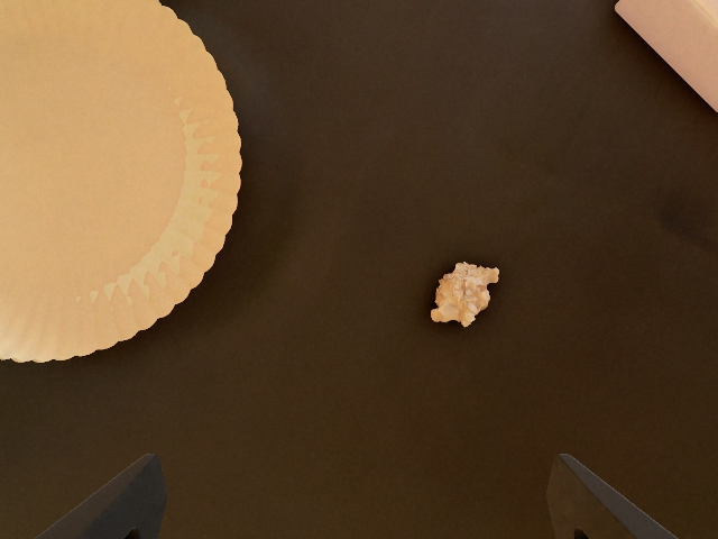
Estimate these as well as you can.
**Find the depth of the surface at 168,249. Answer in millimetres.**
Approximately 253 millimetres.

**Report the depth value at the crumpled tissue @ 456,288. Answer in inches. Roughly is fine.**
Somewhere near 10 inches.

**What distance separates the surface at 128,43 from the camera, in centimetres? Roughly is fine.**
Roughly 26 centimetres from the viewpoint.

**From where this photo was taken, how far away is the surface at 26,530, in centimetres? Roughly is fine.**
That's 28 centimetres.

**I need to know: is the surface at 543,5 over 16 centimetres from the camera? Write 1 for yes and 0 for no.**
1

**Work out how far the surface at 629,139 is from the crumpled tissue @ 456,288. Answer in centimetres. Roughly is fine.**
About 13 centimetres.

